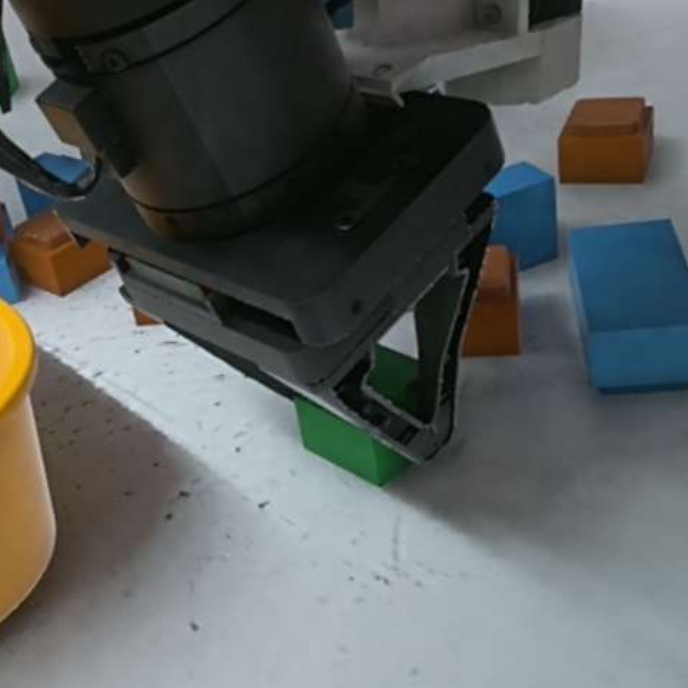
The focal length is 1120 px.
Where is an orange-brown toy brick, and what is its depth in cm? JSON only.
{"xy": [615, 142], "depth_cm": 42.5}
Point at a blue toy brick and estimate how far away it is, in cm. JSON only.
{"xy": [642, 344], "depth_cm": 31.0}
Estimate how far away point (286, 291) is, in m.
0.227
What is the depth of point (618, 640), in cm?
25.1
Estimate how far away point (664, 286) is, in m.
0.323
